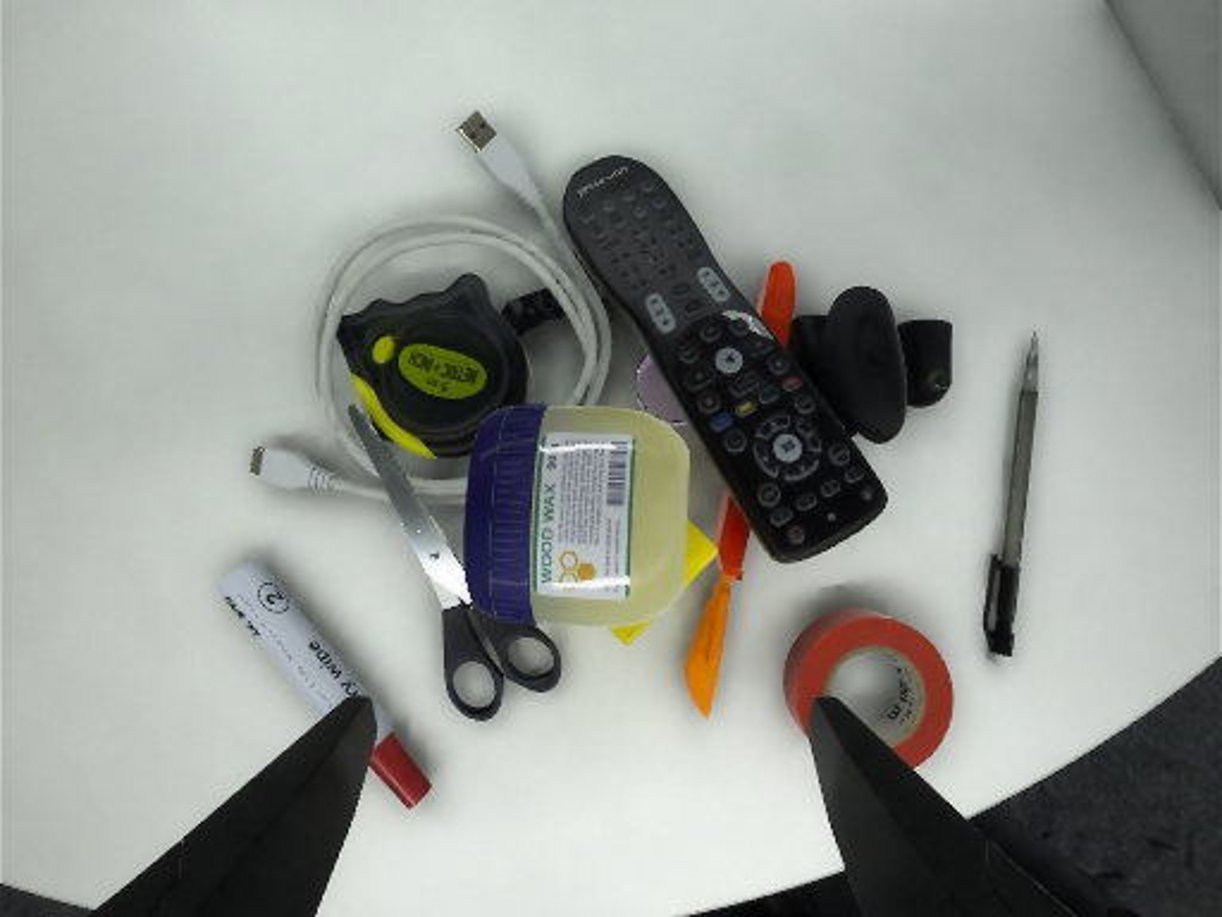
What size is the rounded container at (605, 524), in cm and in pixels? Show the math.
Actual span ≈ 6.7 cm
Opposite edges: (465, 511), (687, 520)
Span in the image = √((687 - 465)² + (520 - 511)²) = 222 px
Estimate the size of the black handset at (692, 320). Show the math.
Actual span ≈ 18.8 cm
Opposite edges: (589, 165), (839, 541)
Span in the image = √((839 - 589)² + (541 - 165)²) = 452 px
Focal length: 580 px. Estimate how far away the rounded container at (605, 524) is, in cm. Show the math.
Depth = focal length × actual span / span in the image = 580 × 6.7 / 222 = 17.5 cm
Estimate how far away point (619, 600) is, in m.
0.171
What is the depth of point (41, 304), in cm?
26.9
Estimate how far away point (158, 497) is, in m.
0.264
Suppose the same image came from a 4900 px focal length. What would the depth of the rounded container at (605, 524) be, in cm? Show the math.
Depth = focal length × actual span / span in the image = 4900 × 6.7 / 222 = 147.9 cm
